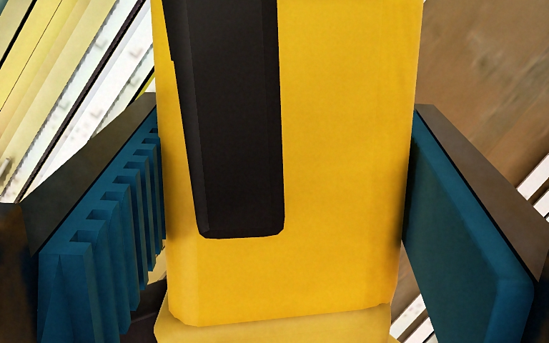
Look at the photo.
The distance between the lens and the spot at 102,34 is 0.17 meters.
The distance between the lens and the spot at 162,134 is 0.07 meters.
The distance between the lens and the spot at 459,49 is 0.17 meters.
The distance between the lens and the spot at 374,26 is 0.06 meters.
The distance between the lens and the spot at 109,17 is 0.16 meters.
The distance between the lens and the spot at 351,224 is 0.07 meters.
